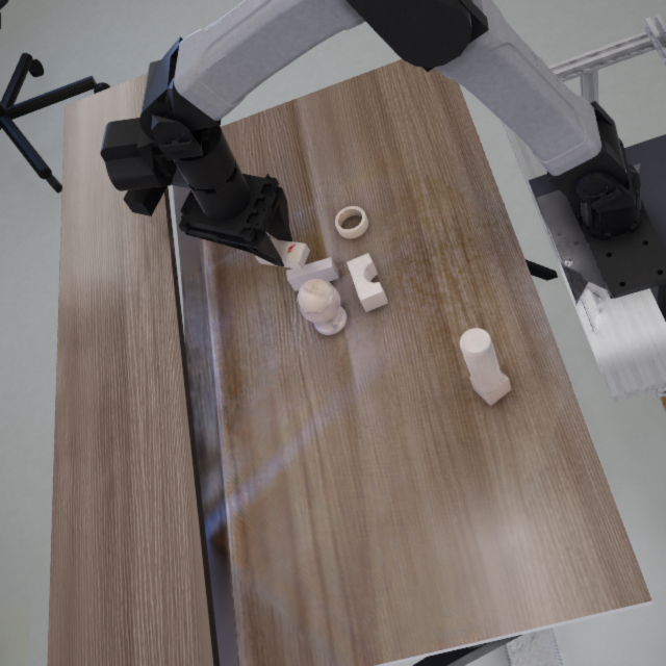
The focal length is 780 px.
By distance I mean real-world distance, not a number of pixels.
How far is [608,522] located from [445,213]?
42.6 cm

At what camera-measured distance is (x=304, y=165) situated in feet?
3.620

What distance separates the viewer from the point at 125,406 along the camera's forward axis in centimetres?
83.0

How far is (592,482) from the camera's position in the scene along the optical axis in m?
0.777

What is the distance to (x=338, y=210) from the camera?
3.428ft

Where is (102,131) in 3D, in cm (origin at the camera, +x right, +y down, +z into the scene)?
(-31.4, -27.4, 106.3)

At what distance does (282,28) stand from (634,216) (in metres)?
0.441

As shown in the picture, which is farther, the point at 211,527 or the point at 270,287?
the point at 270,287

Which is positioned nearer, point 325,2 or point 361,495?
point 325,2

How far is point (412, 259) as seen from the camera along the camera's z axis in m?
0.971

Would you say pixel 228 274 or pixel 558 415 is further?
pixel 228 274

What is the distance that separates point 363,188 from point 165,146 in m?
0.381

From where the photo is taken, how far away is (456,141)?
1.039 meters

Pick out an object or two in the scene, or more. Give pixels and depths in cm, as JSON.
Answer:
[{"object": "wooden egg cup", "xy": [332, 318], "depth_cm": 94.7}, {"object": "light wooden arch block", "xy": [366, 273], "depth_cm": 95.5}, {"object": "wooden rectangular block", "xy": [297, 253], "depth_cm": 92.4}, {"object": "wooden cylinder", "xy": [485, 361], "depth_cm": 76.1}]

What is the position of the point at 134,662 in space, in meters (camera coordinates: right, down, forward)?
(-0.176, 0.293, 0.693)

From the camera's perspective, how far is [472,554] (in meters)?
0.780

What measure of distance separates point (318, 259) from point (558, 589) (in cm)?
49.5

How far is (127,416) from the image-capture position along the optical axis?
2.700ft
